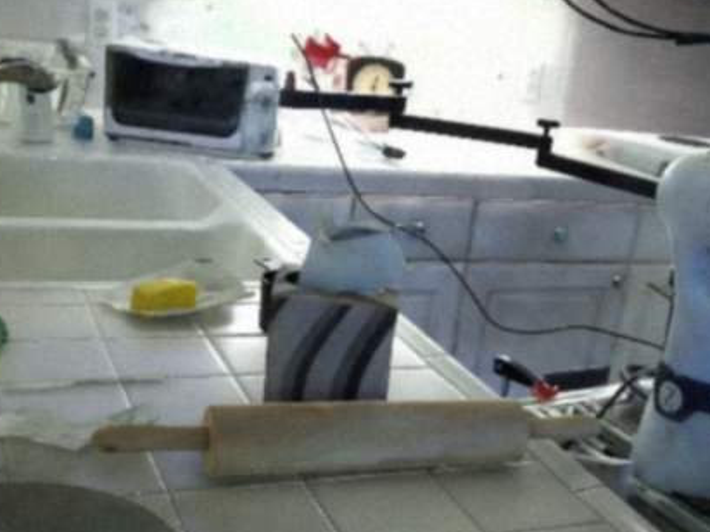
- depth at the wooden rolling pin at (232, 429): 0.8 metres.
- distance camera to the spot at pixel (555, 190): 2.4 metres.
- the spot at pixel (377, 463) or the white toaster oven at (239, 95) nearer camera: The spot at pixel (377, 463).
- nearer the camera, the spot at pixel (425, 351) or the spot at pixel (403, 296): The spot at pixel (425, 351).
